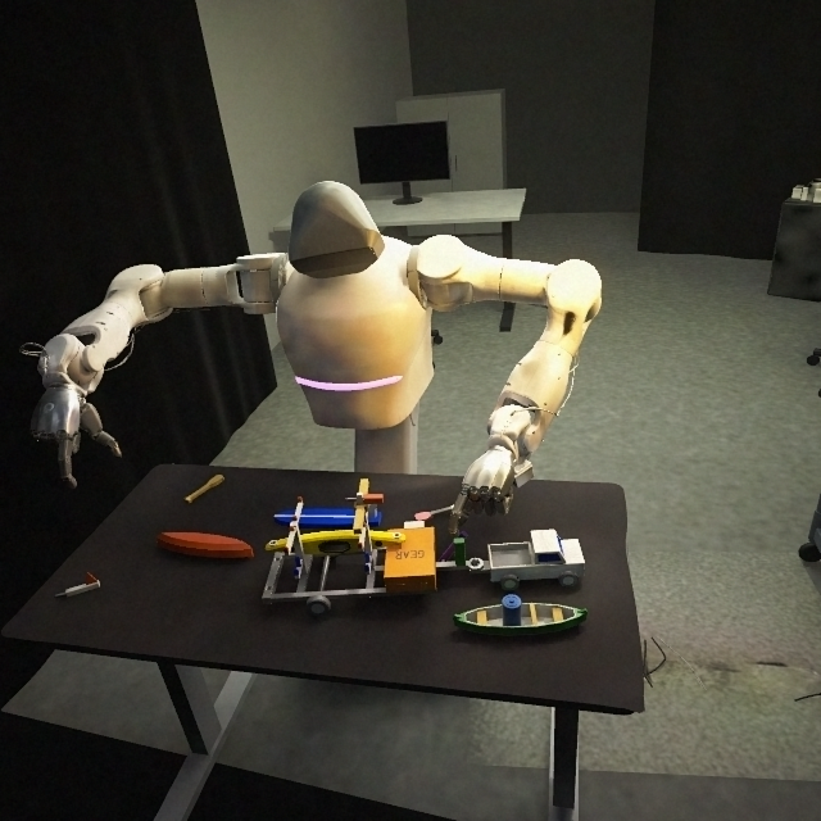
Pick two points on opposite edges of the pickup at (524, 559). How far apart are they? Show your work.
Real size ≈ 18.8 cm
Opposite edges: (483, 561), (583, 557)
Size in the image = √((583 − 483)² + (561 − 557)²) = 100 px
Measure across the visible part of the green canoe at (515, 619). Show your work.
Real size ≈ 22.8 cm
Opposite edges: (454, 622), (585, 616)
Size in the image = √((585 − 454)² + (622 − 616)²) = 131 px
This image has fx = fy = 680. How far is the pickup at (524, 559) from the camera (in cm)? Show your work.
Distance from the camera = focal length × real size / size in the image = 680 × 18.8 / 100 = 127.8 cm
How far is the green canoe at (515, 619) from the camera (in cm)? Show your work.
Distance from the camera = focal length × real size / size in the image = 680 × 22.8 / 131 = 118.4 cm
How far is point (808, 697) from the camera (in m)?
1.844
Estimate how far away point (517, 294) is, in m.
1.420
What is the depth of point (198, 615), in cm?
129.3
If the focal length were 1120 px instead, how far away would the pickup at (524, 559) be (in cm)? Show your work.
Distance from the camera = focal length × real size / size in the image = 1120 × 18.8 / 100 = 210.6 cm
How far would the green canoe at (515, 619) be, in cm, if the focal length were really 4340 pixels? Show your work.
Distance from the camera = focal length × real size / size in the image = 4340 × 22.8 / 131 = 755.4 cm
